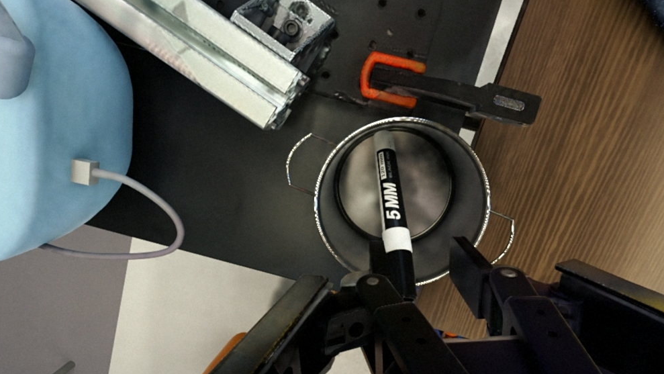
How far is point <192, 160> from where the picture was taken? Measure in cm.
approximately 26.9 centimeters

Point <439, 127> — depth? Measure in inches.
approximately 7.0 inches

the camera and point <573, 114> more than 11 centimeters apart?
yes

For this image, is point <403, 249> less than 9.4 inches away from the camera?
yes

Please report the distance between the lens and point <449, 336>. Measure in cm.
approximately 90.4 centimeters

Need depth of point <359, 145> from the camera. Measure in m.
approximately 0.251 meters

